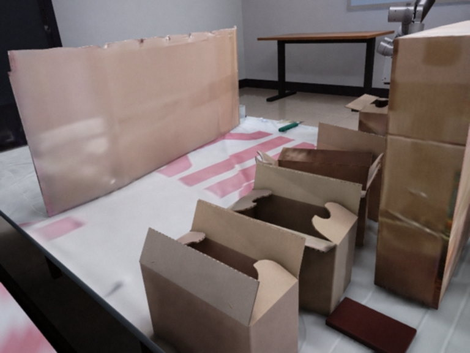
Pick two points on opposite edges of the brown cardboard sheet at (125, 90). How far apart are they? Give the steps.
True size ≈ 42.0 cm
Edges: (120, 41), (136, 180)
Size in pixels = √((136 − 120)² + (180 − 41)²) = 140 px
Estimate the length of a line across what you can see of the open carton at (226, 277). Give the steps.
True size ≈ 23.0 cm
Edges: (141, 272), (298, 283)
Size in pixels = √((298 − 141)² + (283 − 272)²) = 157 px
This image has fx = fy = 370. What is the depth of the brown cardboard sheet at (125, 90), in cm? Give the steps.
Depth = focal length × true size / size in pixels = 370 × 42.0 / 140 = 111.0 cm
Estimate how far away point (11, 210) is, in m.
1.050
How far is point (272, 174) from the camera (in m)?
0.708
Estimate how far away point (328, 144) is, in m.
0.941
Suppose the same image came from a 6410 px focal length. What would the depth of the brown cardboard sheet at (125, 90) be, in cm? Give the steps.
Depth = focal length × true size / size in pixels = 6410 × 42.0 / 140 = 1923.0 cm
